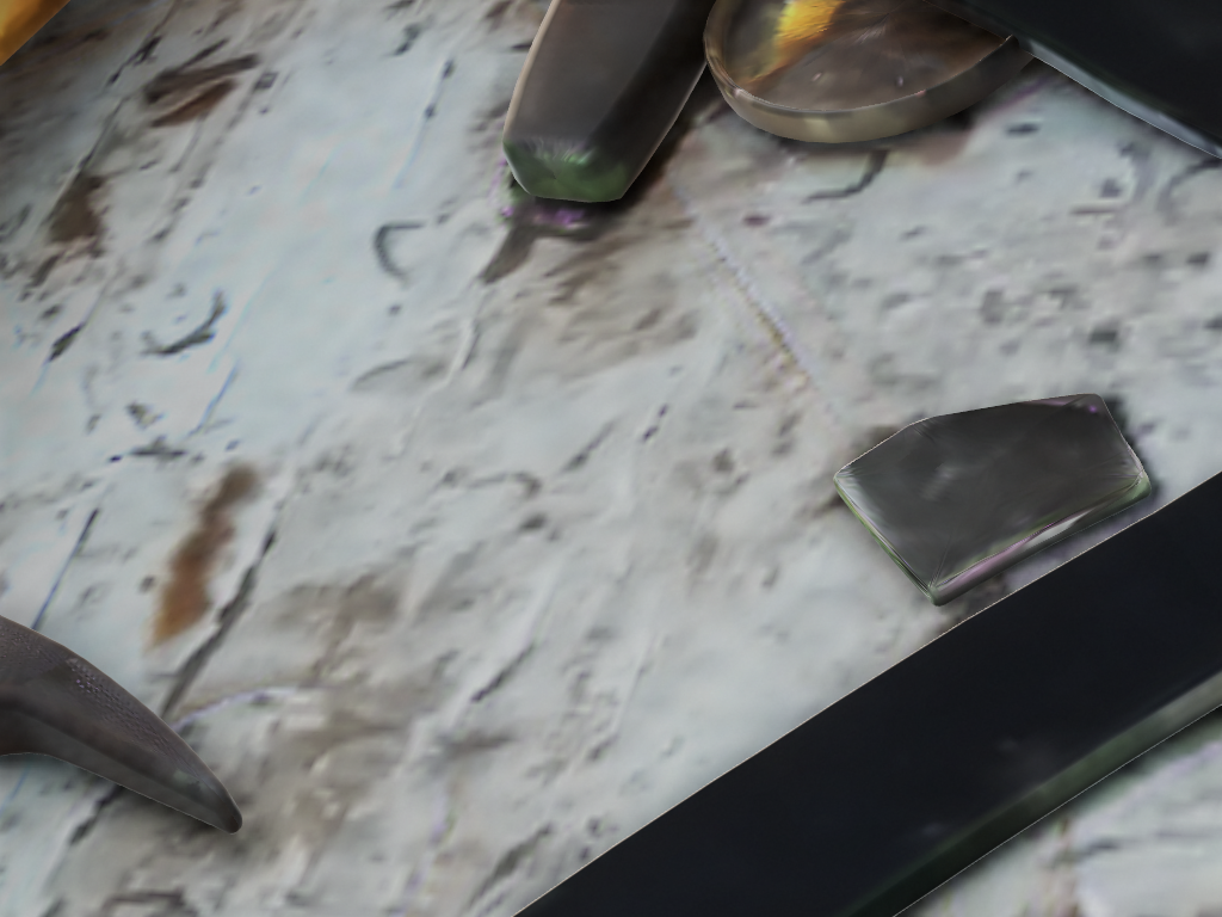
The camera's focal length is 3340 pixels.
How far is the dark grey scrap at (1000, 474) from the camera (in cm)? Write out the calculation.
Actual span: about 4.3 cm
Edges: (876, 541), (1112, 416)
Span in pixels = sqrt((1112 - 876)^2 + (541 - 416)^2) = 267 px
Distance = focal length * actual span / span in pixels = 3340 * 4.3 / 267 = 53.8 cm
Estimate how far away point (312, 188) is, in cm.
66.3
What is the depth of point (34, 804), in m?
0.565
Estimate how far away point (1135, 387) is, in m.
0.548
